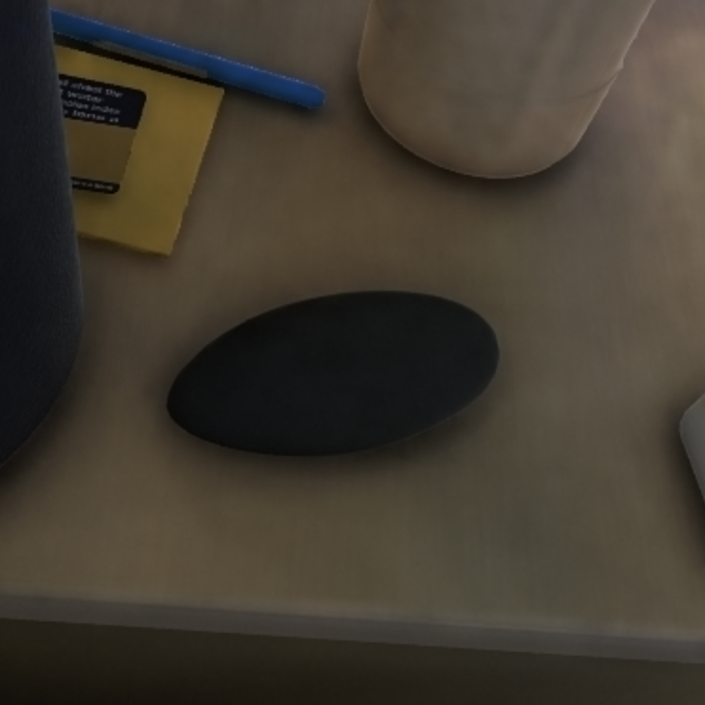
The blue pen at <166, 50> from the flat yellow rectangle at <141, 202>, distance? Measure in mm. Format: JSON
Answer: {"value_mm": 70}
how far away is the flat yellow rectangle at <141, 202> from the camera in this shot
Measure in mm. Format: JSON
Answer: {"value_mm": 290}
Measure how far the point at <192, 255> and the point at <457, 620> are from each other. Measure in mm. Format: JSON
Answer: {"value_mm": 140}
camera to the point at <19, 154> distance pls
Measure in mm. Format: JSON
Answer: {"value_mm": 159}
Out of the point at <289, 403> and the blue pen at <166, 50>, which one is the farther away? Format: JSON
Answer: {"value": "blue pen at <166, 50>"}
